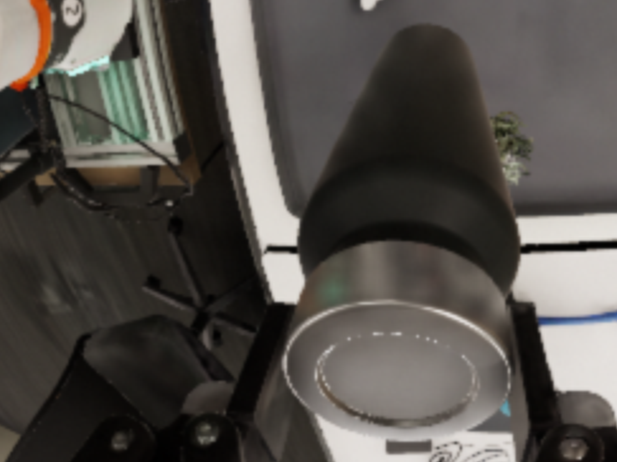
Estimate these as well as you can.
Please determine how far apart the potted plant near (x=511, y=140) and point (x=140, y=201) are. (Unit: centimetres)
59.0 cm
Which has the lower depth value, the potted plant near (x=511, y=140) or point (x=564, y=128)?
The potted plant near (x=511, y=140)
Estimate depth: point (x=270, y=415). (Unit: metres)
0.103 m
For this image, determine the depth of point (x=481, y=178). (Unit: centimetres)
12.6 cm
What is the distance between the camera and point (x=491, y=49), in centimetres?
46.0 cm
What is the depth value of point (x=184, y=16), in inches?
52.1 in
